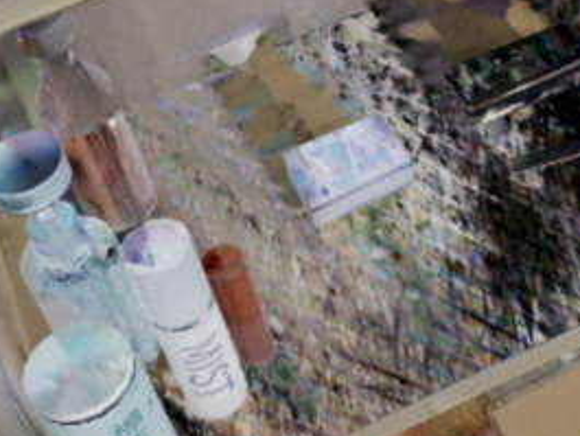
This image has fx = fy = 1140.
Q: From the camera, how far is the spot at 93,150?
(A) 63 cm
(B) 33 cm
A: (A) 63 cm
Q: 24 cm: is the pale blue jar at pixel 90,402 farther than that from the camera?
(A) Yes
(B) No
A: (A) Yes
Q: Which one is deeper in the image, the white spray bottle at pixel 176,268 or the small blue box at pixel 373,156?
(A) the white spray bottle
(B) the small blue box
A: (B) the small blue box
